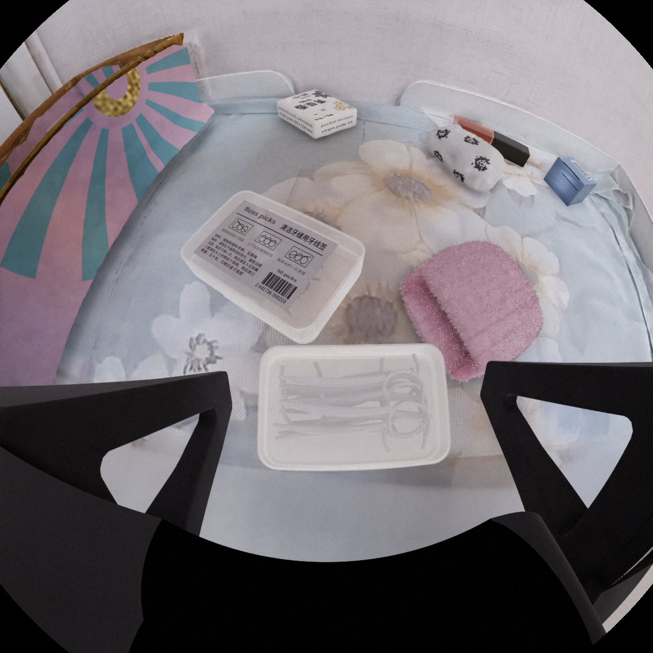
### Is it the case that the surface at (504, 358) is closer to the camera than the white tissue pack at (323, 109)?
Yes.

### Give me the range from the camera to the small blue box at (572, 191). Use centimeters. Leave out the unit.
17.2

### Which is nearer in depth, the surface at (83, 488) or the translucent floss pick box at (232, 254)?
surface at (83, 488)

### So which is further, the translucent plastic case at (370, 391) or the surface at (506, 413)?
translucent plastic case at (370, 391)

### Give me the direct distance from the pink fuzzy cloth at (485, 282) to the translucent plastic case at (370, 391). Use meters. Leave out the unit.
0.078

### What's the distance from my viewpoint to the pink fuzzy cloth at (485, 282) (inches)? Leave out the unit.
4.9

